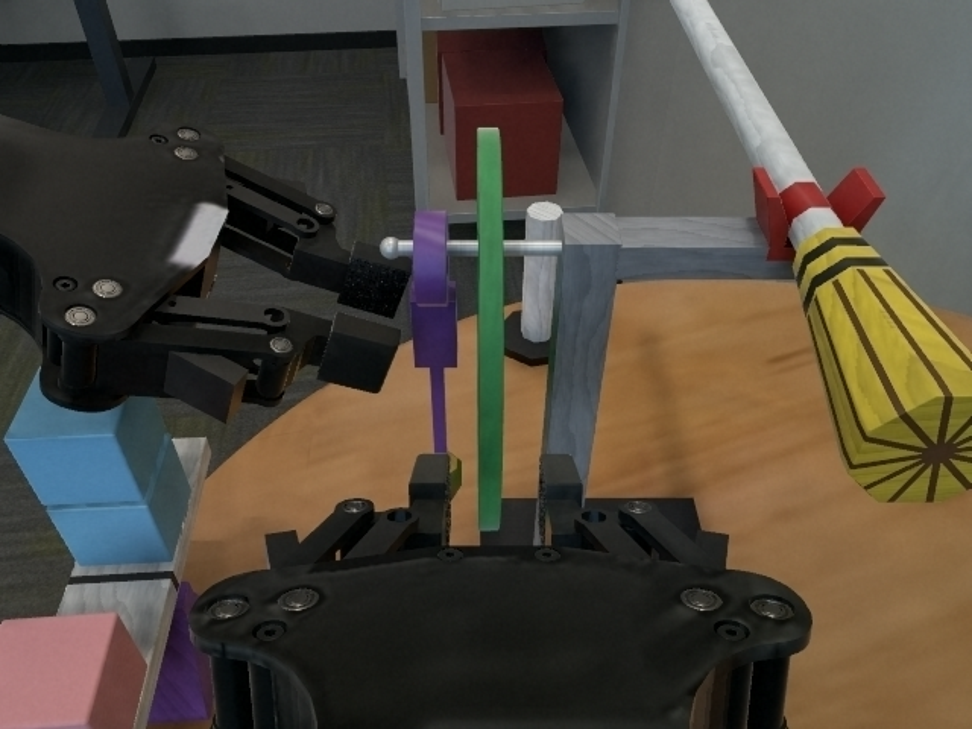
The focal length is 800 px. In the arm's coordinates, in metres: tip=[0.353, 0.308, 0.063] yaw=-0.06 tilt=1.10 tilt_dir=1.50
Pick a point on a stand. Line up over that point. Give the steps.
Stand: pixel (647, 242)
Spot straight below the gripper: below the picture
Offset right in the picture: about 0.038 m
Offset up in the picture: about 0.049 m
Picture right, in the arm's axes = (cos(yaw), sin(yaw)) = (cos(-0.06), sin(-0.06)) = (0.998, -0.060)
Picture up, in the arm's axes = (-sin(yaw), cos(yaw)) = (0.060, 0.998)
Move = offset right * picture right + offset up * picture up = 0.038 * (0.998, -0.060) + 0.049 * (0.060, 0.998) = (0.041, 0.047) m
Target = tip + move = (0.353, 0.308) + (0.041, 0.047) = (0.394, 0.355) m
Distance to move = sqrt(0.041^2 + 0.047^2) = 0.062 m
Lined up already (within 0.02 m)? 0.062 >= 0.02, so no
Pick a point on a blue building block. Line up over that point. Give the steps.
Blue building block: pixel (154, 517)
Spot straight below the gripper: below the picture
Offset right in the picture: about -0.102 m
Offset up in the picture: about 0.032 m
Picture right, in the arm's axes = (cos(yaw), sin(yaw)) = (cos(-0.06), sin(-0.06)) = (0.998, -0.060)
Picture up, in the arm's axes = (-sin(yaw), cos(yaw)) = (0.060, 0.998)
Move = offset right * picture right + offset up * picture up = -0.102 * (0.998, -0.060) + 0.032 * (0.060, 0.998) = (-0.100, 0.038) m
Target = tip + move = (0.353, 0.308) + (-0.100, 0.038) = (0.253, 0.346) m
Distance to move = sqrt((-0.100)^2 + 0.038^2) = 0.107 m
Lined up already (within 0.02 m)? 0.107 >= 0.02, so no
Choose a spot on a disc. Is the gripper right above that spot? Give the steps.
Disc: pixel (489, 204)
Spot straight below the gripper: below the picture
Offset right in the picture: about -0.001 m
Offset up in the picture: about 0.054 m
Picture right, in the arm's axes = (cos(yaw), sin(yaw)) = (cos(-0.06), sin(-0.06)) = (0.998, -0.060)
Picture up, in the arm's axes = (-sin(yaw), cos(yaw)) = (0.060, 0.998)
Move = offset right * picture right + offset up * picture up = -0.001 * (0.998, -0.060) + 0.054 * (0.060, 0.998) = (0.002, 0.054) m
Target = tip + move = (0.353, 0.308) + (0.002, 0.054) = (0.355, 0.362) m
Distance to move = sqrt(0.002^2 + 0.054^2) = 0.054 m
Lined up (within 0.02 m)? 0.054 >= 0.02, so no
